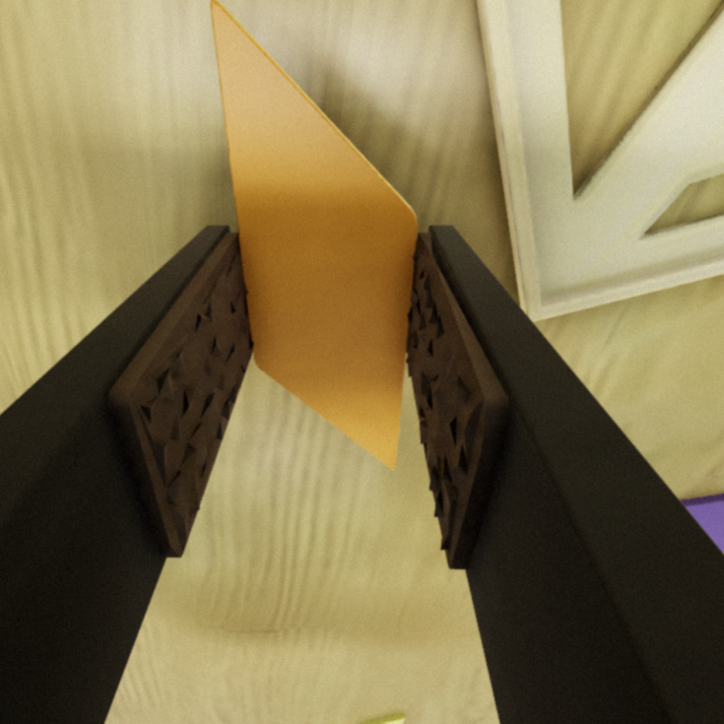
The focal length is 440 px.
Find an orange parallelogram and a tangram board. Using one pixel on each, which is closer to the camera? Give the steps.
Orange parallelogram: at (362, 245), depth ≈ 7.3 cm
Tangram board: at (689, 136), depth ≈ 9.4 cm
Comparison: 7.3 < 9.4
Answer: orange parallelogram
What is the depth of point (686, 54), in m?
0.087
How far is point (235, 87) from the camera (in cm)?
6.2
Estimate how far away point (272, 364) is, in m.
0.087
